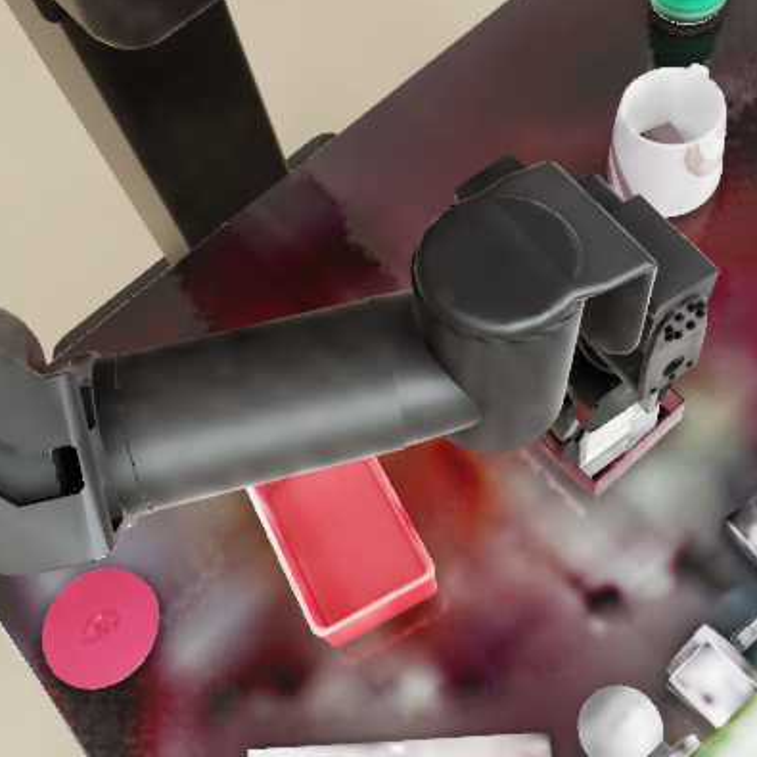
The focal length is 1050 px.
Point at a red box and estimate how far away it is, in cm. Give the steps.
Location: (328, 526)
Opposite edges: (285, 570), (406, 514)
Size in pixels = sqrt((406 - 285)^2 + (570 - 514)^2) = 133 px
True size: about 9.4 cm
Depth = focal length * true size / size in pixels = 1050 * 9.4 / 133 = 74.2 cm
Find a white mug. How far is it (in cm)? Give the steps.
Location: (660, 91)
Opposite edges: (613, 133), (724, 143)
Size in pixels = sqrt((724 - 613)^2 + (143 - 133)^2) = 111 px
True size: about 8.9 cm
Depth = focal length * true size / size in pixels = 1050 * 8.9 / 111 = 84.2 cm
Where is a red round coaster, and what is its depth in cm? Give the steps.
Location: (119, 625)
Opposite edges: (100, 569), (100, 687)
Size in pixels = 687 - 569 = 118 px
True size: about 8.9 cm
Depth = focal length * true size / size in pixels = 1050 * 8.9 / 118 = 79.2 cm
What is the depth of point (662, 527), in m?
0.78
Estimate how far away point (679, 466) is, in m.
0.80
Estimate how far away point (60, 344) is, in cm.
153.6
